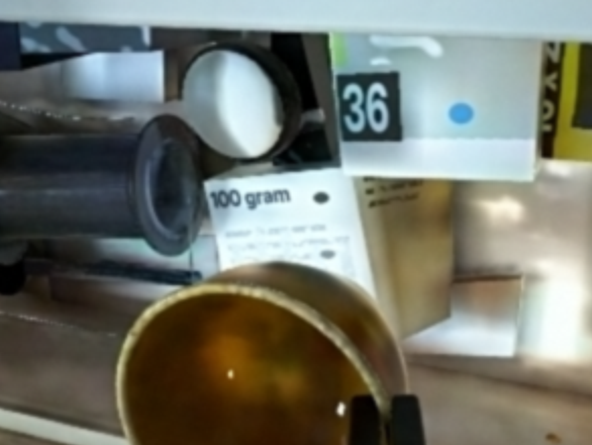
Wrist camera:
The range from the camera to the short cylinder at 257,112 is 38.6 centimeters.
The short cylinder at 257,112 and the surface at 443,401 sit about 19.6 centimeters from each other.
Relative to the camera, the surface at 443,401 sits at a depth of 43.3 centimeters.
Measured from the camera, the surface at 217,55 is 38.8 centimeters away.
